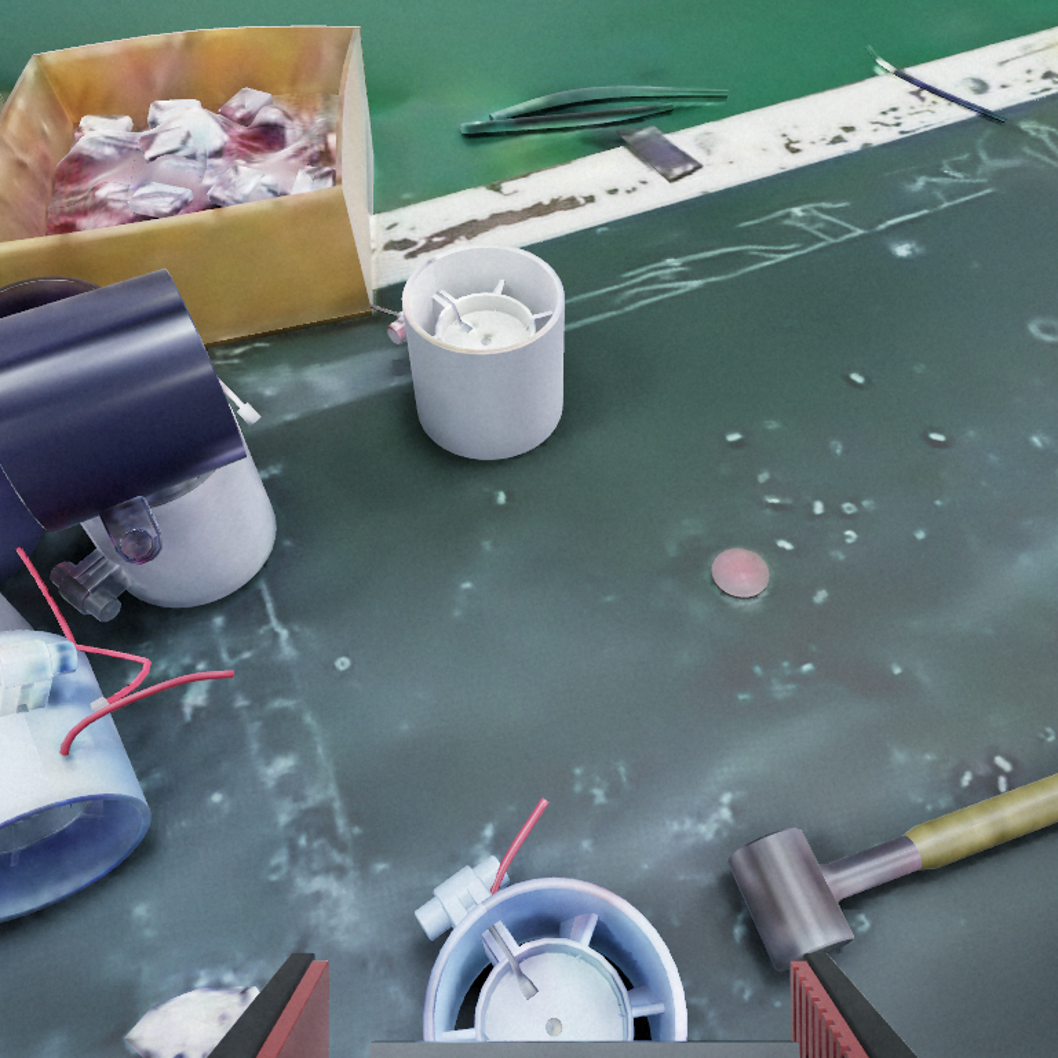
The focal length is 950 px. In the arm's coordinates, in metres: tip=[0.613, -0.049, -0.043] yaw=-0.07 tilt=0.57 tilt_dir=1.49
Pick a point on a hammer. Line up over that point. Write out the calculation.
Hammer: pixel (806, 914)
Spot straight below the gripper: (556, 1008)
Error right in the picture ≈ 0.065 m
Error up in the picture ≈ 0.024 m
Picture right, in the arm's axes = (cos(yaw), sin(yaw)) = (cos(-0.07), sin(-0.07)) = (0.998, -0.070)
Picture up, in the arm's axes = (-sin(yaw), cos(yaw)) = (0.070, 0.998)
Move = error right × picture right + error up × picture up = 0.065 × (0.998, -0.070) + 0.024 × (0.070, 0.998) = (0.067, 0.019) m
Target = tip + move = (0.613, -0.049) + (0.067, 0.019) = (0.680, -0.030) m
Length of the move = √(0.067² + 0.019²) = 0.070 m
Lined up before moving (within 0.02 m)? 0.070 ≥ 0.02, so no
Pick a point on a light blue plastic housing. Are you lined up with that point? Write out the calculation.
Light blue plastic housing: pixel (564, 914)
Spot straight below the gripper: (556, 1008)
Error right in the picture ≈ 0.003 m
Error up in the picture ≈ 0.020 m
Picture right, in the arm's axes = (cos(yaw), sin(yaw)) = (cos(-0.07), sin(-0.07)) = (0.998, -0.070)
Picture up, in the arm's axes = (-sin(yaw), cos(yaw)) = (0.070, 0.998)
Move = error right × picture right + error up × picture up = 0.003 × (0.998, -0.070) + 0.020 × (0.070, 0.998) = (0.004, 0.020) m
Target = tip + move = (0.613, -0.049) + (0.004, 0.020) = (0.617, -0.029) m
Length of the move = √(0.004² + 0.020²) = 0.02040 m
Lined up (within 0.02 m)? 0.02040 ≥ 0.02, so no
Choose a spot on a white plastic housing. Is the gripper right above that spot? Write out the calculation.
White plastic housing: pixel (470, 316)
Spot straight below the gripper: (556, 1008)
Error right in the picture ≈ -0.030 m
Error up in the picture ≈ 0.231 m
Picture right, in the arm's axes = (cos(yaw), sin(yaw)) = (cos(-0.07), sin(-0.07)) = (0.998, -0.070)
Picture up, in the arm's axes = (-sin(yaw), cos(yaw)) = (0.070, 0.998)
Move = error right × picture right + error up × picture up = -0.030 × (0.998, -0.070) + 0.231 × (0.070, 0.998) = (-0.014, 0.233) m
Target = tip + move = (0.613, -0.049) + (-0.014, 0.233) = (0.599, 0.184) m
Length of the move = √((-0.014)² + 0.233²) = 0.233 m
Lined up (within 0.02 m)? 0.233 ≥ 0.02, so no
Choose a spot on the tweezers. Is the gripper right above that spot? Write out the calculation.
Tweezers: pixel (569, 119)
Spot straight below the gripper: (556, 1008)
Error right in the picture ≈ 0.010 m
Error up in the picture ≈ 0.434 m
Picture right, in the arm's axes = (cos(yaw), sin(yaw)) = (cos(-0.07), sin(-0.07)) = (0.998, -0.070)
Picture up, in the arm's axes = (-sin(yaw), cos(yaw)) = (0.070, 0.998)
Move = error right × picture right + error up × picture up = 0.010 × (0.998, -0.070) + 0.434 × (0.070, 0.998) = (0.040, 0.432) m
Target = tip + move = (0.613, -0.049) + (0.040, 0.432) = (0.653, 0.383) m
Length of the move = √(0.040² + 0.432²) = 0.434 m
Lined up (within 0.02 m)? 0.434 ≥ 0.02, so no
